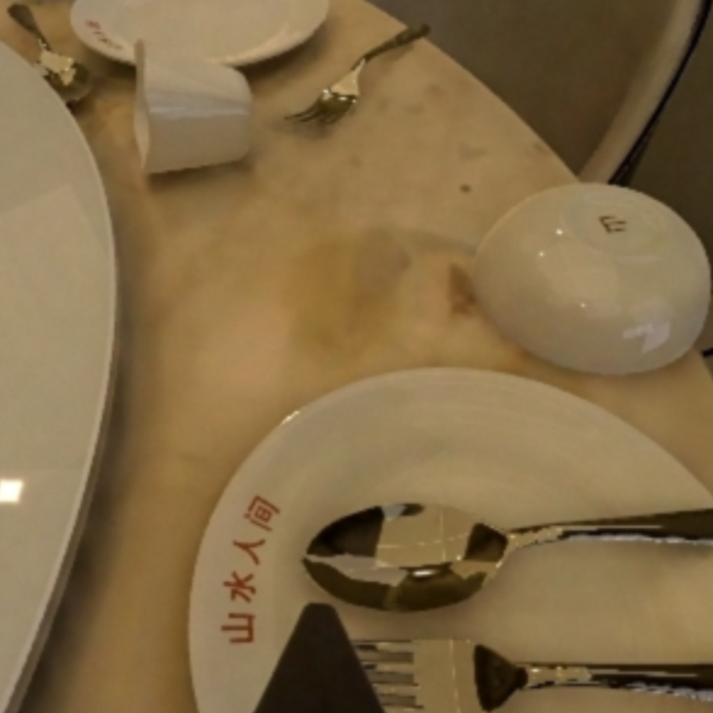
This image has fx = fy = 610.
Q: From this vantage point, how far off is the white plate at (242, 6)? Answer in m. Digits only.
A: 0.535
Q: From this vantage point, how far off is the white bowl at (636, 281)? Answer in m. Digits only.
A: 0.294
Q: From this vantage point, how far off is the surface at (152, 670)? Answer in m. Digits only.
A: 0.207
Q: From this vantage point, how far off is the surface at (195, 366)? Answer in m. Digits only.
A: 0.296
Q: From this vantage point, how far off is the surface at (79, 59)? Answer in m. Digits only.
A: 0.480
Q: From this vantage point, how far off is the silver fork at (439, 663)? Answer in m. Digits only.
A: 0.207
